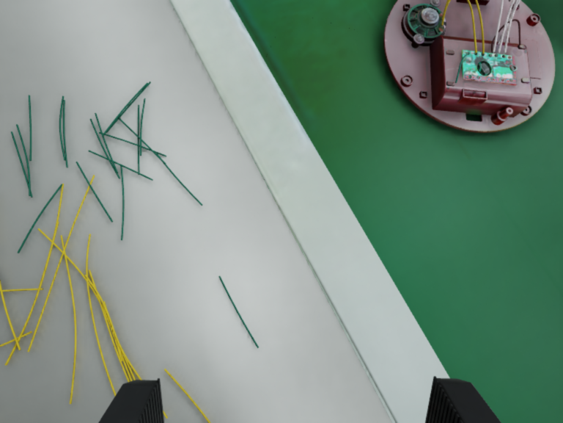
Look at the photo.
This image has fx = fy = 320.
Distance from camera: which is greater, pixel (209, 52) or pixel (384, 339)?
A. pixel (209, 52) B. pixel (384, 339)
A. pixel (209, 52)
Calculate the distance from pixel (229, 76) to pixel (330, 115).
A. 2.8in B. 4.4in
A. 2.8in
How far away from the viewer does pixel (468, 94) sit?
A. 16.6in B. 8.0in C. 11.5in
B. 8.0in
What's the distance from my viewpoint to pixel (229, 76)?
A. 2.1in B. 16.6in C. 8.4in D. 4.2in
C. 8.4in
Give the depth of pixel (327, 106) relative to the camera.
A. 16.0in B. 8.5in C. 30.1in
B. 8.5in
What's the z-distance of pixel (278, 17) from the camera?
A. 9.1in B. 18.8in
A. 9.1in
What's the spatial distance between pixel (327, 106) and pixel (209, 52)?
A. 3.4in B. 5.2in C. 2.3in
A. 3.4in
